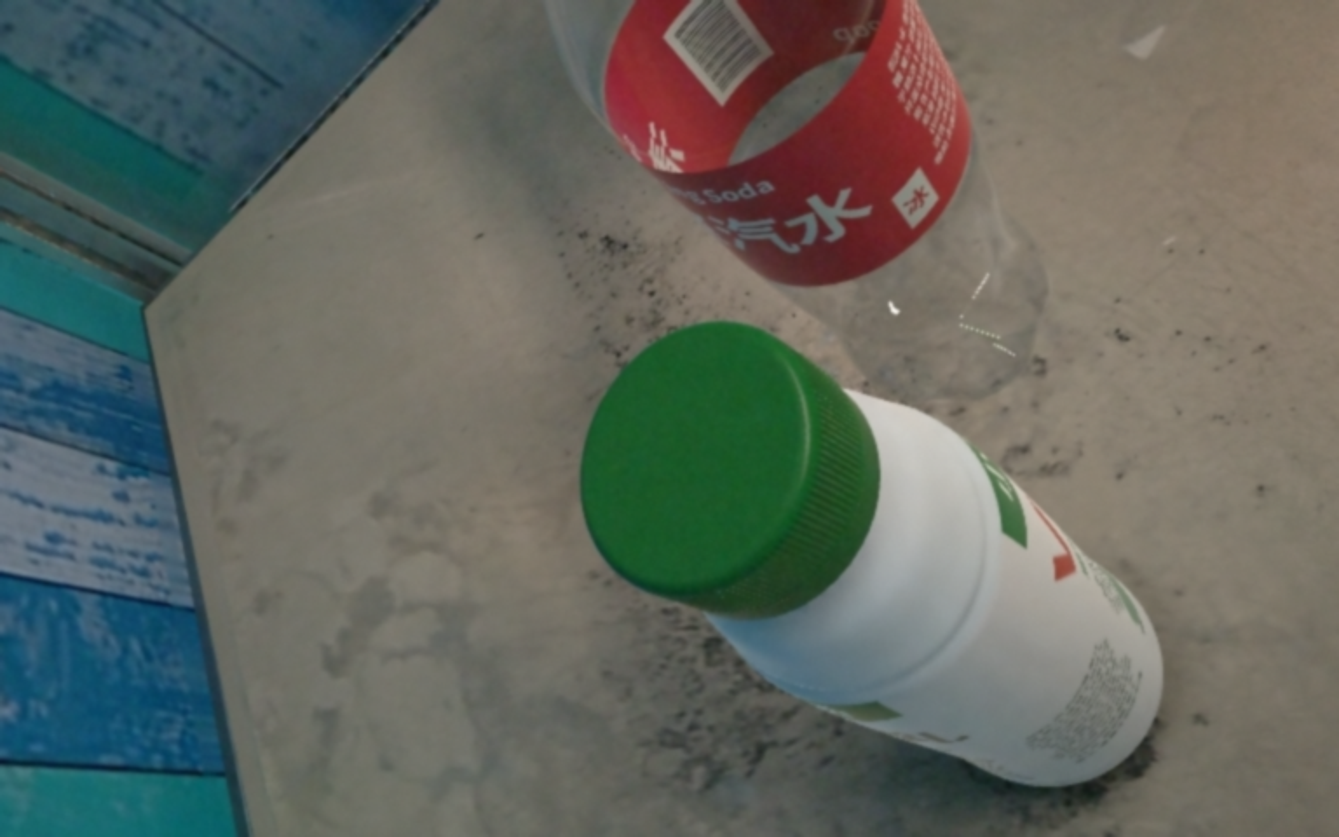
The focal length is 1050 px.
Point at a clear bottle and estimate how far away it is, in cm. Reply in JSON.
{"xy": [924, 299], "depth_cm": 27.2}
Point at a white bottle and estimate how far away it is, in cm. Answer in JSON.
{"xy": [935, 600], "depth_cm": 16.1}
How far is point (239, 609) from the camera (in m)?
0.50
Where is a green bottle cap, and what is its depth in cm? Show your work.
Pixel: (710, 499)
Endpoints: (659, 596), (785, 343)
Size in the image = √((785 - 659)² + (596 - 343)²) = 283 px
True size ≈ 3.8 cm
Depth = focal length · true size / size in the image = 1050 · 3.8 / 283 = 14.1 cm
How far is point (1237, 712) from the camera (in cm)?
27.2
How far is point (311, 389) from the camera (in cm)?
53.4
